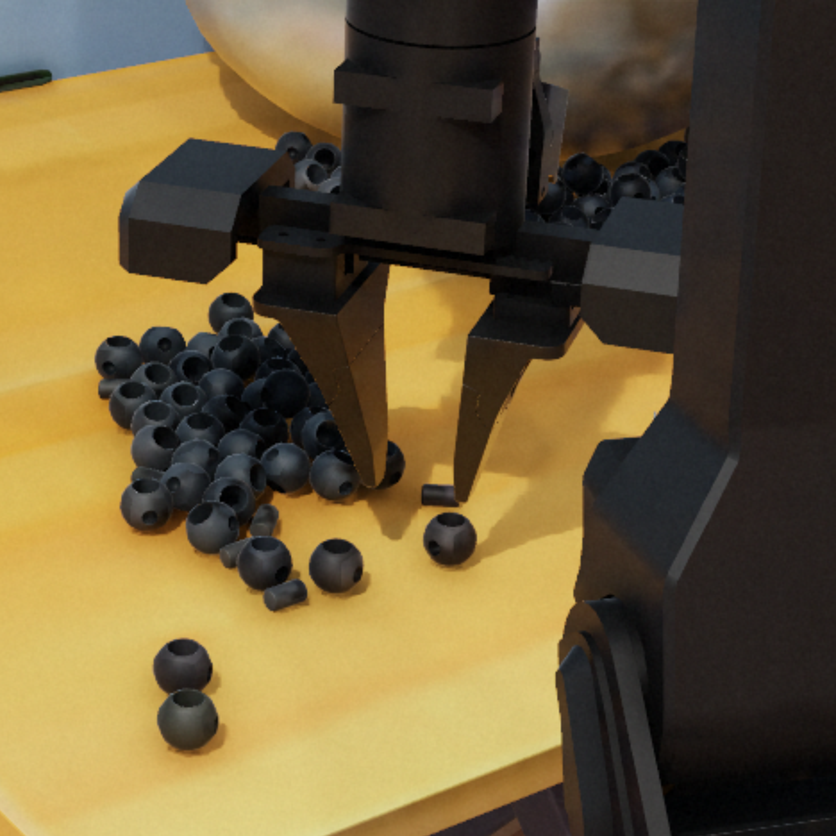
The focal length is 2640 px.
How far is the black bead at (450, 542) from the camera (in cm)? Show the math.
Real size ≈ 1.9 cm
Endpoints: (450, 513), (450, 566)
Size in pixels = 566 - 513 = 53 px
Depth = focal length × real size / size in pixels = 2640 × 1.9 / 53 = 94.6 cm
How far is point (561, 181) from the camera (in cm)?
111.8
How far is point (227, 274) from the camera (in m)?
1.087
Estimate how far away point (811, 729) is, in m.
0.580
